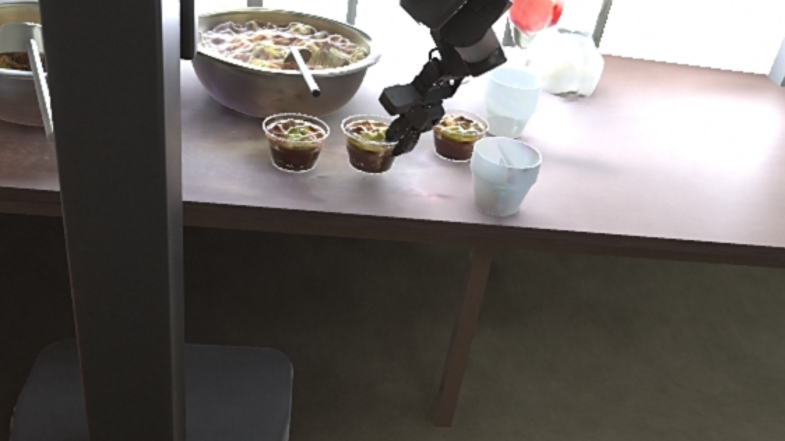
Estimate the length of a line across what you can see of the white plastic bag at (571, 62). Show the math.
Physical size ~ 25.1 cm
Endpoints: (528, 52), (601, 70)
Size in pixels = sqrt((601 - 528)**2 + (70 - 52)**2) = 75 px
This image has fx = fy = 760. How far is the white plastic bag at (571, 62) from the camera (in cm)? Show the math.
Depth = focal length * physical size / size in pixels = 760 * 25.1 / 75 = 254.3 cm
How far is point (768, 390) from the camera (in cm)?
249.4
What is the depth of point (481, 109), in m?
2.172
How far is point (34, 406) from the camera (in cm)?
160.0
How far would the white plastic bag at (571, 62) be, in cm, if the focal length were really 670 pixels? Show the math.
Depth = focal length * physical size / size in pixels = 670 * 25.1 / 75 = 224.2 cm
